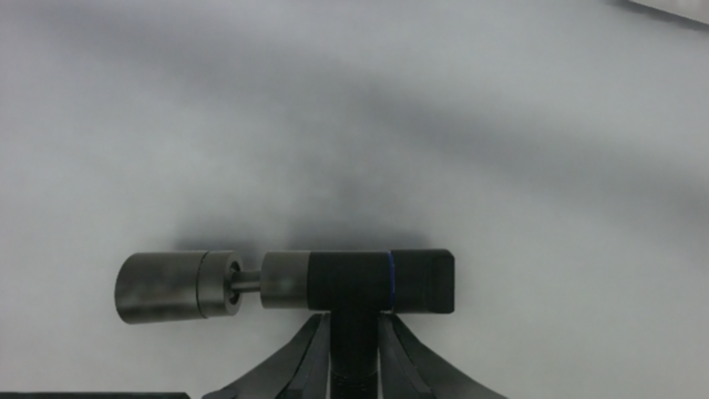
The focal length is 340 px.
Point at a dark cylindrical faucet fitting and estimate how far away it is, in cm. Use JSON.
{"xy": [151, 294], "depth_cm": 12.5}
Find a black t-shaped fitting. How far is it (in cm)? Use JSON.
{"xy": [336, 284], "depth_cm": 12.9}
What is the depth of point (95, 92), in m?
0.17
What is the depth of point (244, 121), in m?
0.17
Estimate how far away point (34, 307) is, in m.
0.16
